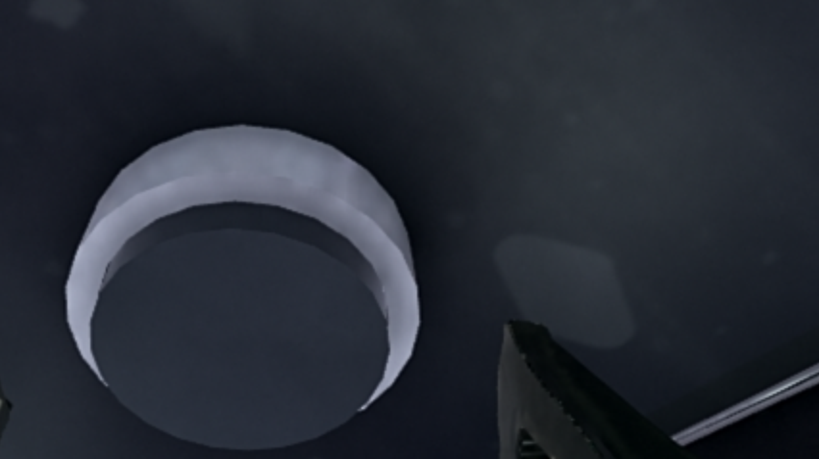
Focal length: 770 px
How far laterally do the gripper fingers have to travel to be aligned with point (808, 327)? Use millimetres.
right by 94
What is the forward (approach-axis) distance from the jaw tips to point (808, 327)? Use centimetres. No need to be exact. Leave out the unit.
2
